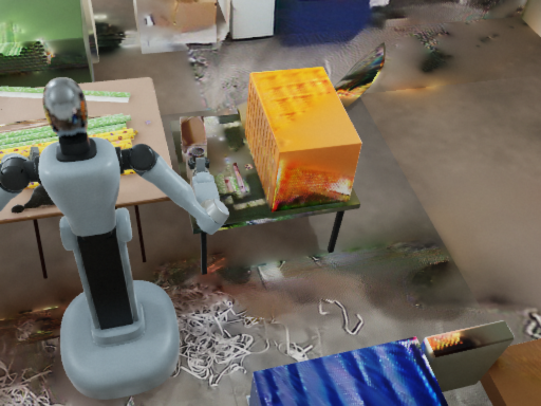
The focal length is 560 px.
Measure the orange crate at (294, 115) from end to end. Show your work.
Physical size ≈ 76.8 cm
Edges: (294, 68), (313, 205)
Size in pixels = √((313 - 294)² + (205 - 68)²) = 138 px
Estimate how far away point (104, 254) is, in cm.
231.5
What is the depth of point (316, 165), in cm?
276.2
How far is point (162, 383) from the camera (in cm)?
274.6
